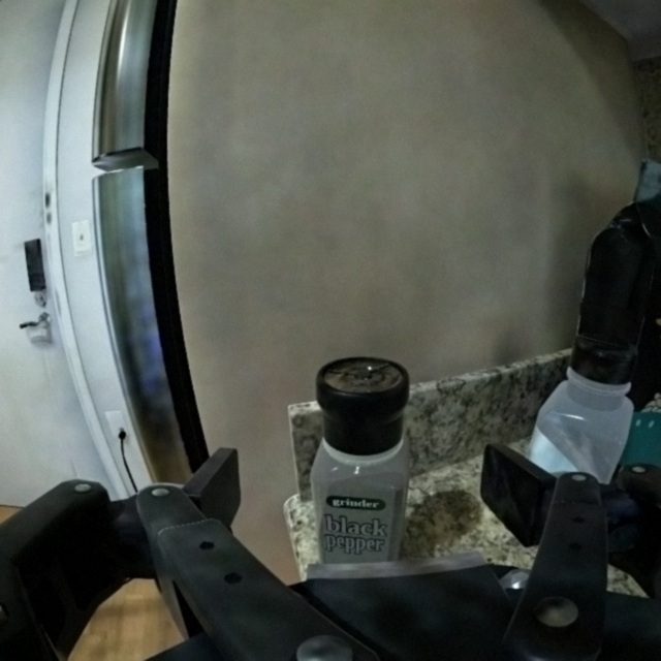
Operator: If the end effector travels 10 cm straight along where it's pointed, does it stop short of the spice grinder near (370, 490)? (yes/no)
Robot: no
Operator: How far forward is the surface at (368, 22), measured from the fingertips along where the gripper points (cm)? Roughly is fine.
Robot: 8 cm or so.
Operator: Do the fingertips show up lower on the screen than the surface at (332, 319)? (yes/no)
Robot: Yes.
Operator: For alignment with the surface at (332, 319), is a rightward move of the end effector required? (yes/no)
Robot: no
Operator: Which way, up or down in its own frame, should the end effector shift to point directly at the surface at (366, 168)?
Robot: Move up.
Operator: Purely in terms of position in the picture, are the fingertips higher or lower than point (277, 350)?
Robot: The fingertips are lower in the picture.
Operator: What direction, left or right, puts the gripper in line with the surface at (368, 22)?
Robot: Looks like right.
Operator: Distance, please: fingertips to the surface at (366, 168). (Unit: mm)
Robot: Around 220 mm, I'd say.
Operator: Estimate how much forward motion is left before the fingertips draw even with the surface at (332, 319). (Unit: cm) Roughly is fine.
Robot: 16 cm in the pointing direction.
